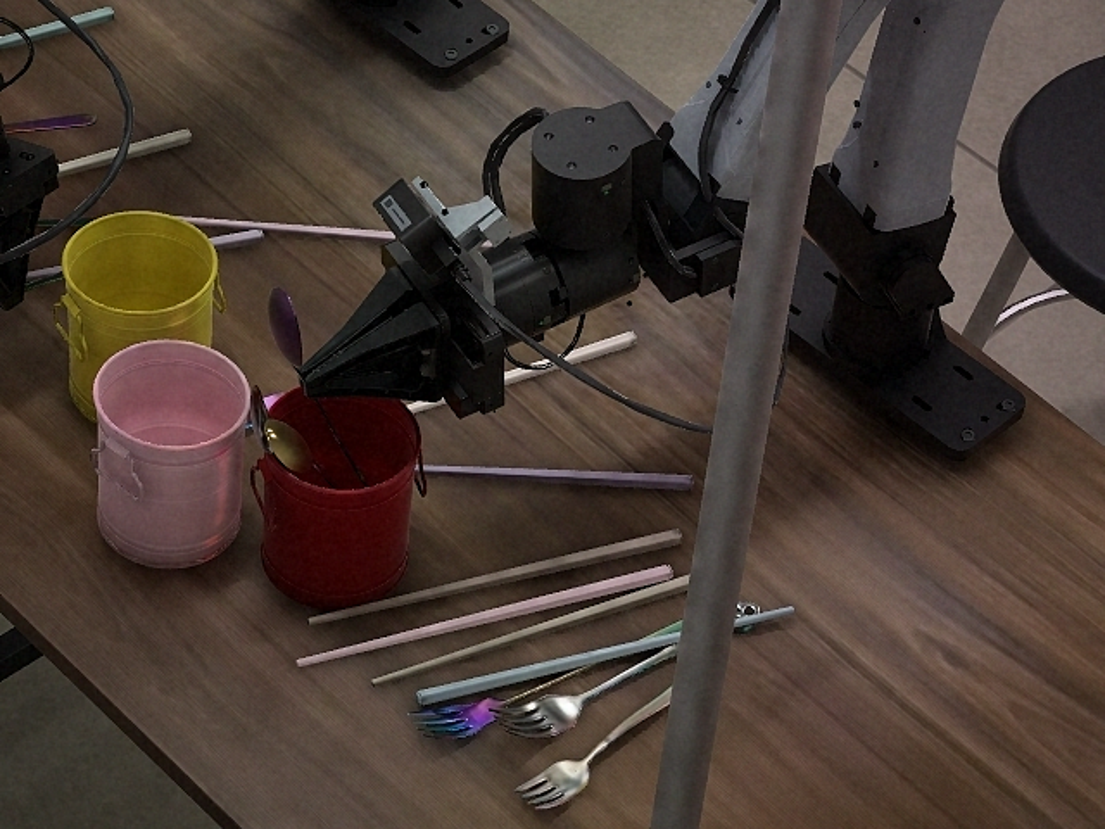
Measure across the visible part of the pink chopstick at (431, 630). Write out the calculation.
Actual size ≈ 23.6 cm
Opposite edges: (297, 664), (673, 570)
Size in the image = √((673 − 297)² + (664 − 570)²) = 388 px
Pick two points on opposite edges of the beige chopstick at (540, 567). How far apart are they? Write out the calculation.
Actual size ≈ 23.6 cm
Opposite edges: (307, 621), (681, 535)
Size in the image = √((681 − 307)² + (621 − 535)²) = 384 px
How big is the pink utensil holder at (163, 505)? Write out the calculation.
Actual size ≈ 13.6 cm
Opposite edges: (163, 567), (174, 340)
Size in the image = √((174 − 163)² + (567 − 340)²) = 227 px
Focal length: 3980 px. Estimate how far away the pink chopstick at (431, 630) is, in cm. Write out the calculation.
Distance = focal length × actual size / size in the image = 3980 × 23.6 / 388 = 242.1 cm
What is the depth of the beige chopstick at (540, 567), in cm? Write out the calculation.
Distance = focal length × actual size / size in the image = 3980 × 23.6 / 384 = 244.6 cm
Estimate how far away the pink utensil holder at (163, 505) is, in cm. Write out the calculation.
Distance = focal length × actual size / size in the image = 3980 × 13.6 / 227 = 238.4 cm
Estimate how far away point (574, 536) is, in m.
2.412
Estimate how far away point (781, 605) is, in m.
2.388
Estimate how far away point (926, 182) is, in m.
2.369
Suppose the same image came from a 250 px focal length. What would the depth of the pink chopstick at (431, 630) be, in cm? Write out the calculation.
Distance = focal length × actual size / size in the image = 250 × 23.6 / 388 = 15.2 cm
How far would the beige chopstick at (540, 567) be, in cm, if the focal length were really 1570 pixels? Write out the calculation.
Distance = focal length × actual size / size in the image = 1570 × 23.6 / 384 = 96.5 cm
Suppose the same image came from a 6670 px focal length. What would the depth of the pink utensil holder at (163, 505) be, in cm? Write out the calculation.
Distance = focal length × actual size / size in the image = 6670 × 13.6 / 227 = 399.6 cm
